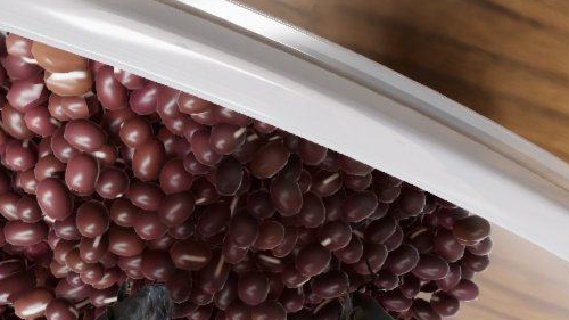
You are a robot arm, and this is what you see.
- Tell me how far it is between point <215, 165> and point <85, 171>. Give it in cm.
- Just about 2.4 cm.
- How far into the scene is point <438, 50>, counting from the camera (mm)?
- It's 127 mm away.
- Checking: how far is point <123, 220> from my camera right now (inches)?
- It's roughly 3.8 in from the lens.
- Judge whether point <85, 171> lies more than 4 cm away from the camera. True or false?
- true
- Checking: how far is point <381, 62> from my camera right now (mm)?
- Estimated at 128 mm.
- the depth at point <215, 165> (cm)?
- The depth is 9.5 cm.
